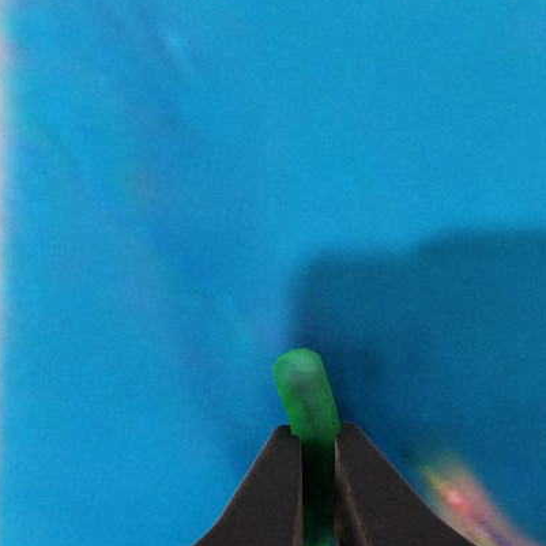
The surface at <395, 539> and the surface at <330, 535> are 0.042 metres apart.
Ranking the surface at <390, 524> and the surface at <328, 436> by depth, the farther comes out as the surface at <328, 436>.
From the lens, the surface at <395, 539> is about 0.073 metres away.
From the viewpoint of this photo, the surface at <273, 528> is 0.077 metres away.
